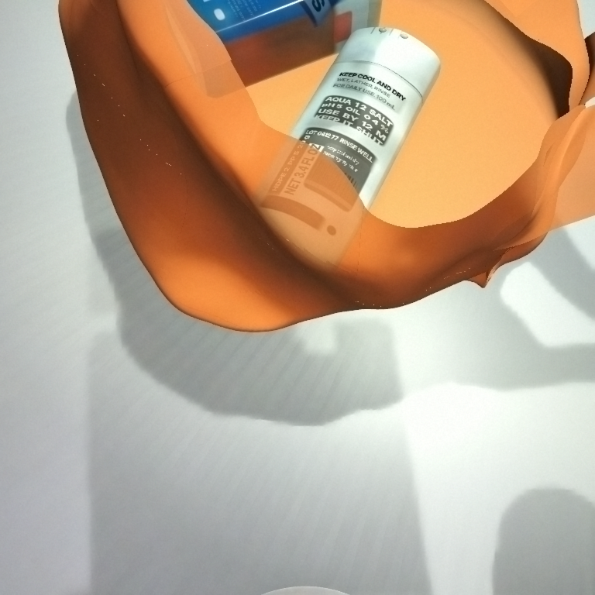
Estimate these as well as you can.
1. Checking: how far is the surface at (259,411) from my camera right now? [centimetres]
24.6 centimetres
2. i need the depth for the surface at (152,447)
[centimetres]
24.1 centimetres
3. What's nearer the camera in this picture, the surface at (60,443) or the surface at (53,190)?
The surface at (60,443)
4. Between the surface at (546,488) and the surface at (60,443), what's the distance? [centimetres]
18.3 centimetres
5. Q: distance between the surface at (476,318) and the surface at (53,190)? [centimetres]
19.5 centimetres
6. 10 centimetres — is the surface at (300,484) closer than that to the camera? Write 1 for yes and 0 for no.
0
